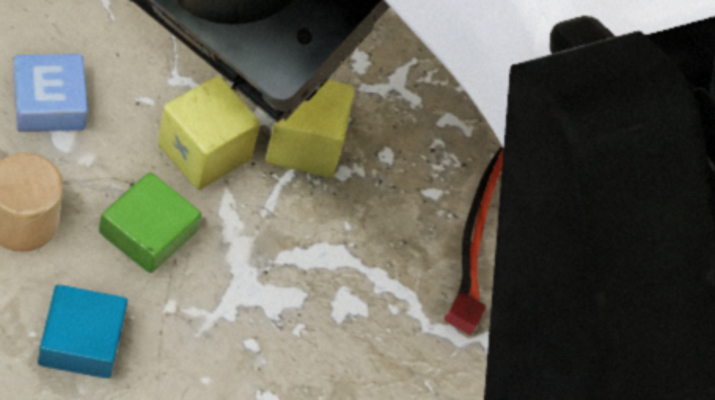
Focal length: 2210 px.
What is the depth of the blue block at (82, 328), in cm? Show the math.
Physical size ≈ 3.3 cm
Endpoints: (74, 373), (90, 290)
Size in the image = √((90 - 74)² + (373 - 290)²) = 85 px
Depth = focal length · physical size / size in the image = 2210 · 3.3 / 85 = 85.8 cm
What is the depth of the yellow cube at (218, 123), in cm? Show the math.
Physical size ≈ 4.0 cm
Endpoints: (172, 162), (243, 102)
Size in the image = √((243 - 172)² + (162 - 102)²) = 93 px
Depth = focal length · physical size / size in the image = 2210 · 4.0 / 93 = 95.1 cm
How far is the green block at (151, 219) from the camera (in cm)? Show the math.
Physical size ≈ 3.3 cm
Endpoints: (121, 250), (178, 193)
Size in the image = √((178 - 121)² + (250 - 193)²) = 81 px
Depth = focal length · physical size / size in the image = 2210 · 3.3 / 81 = 90.0 cm
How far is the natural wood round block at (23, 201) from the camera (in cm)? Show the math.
Physical size ≈ 4.0 cm
Endpoints: (20, 250), (27, 153)
Size in the image = √((27 - 20)² + (250 - 153)²) = 97 px
Depth = focal length · physical size / size in the image = 2210 · 4.0 / 97 = 91.1 cm
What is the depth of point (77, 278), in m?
0.89
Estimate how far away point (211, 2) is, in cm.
73.1
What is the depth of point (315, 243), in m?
0.92
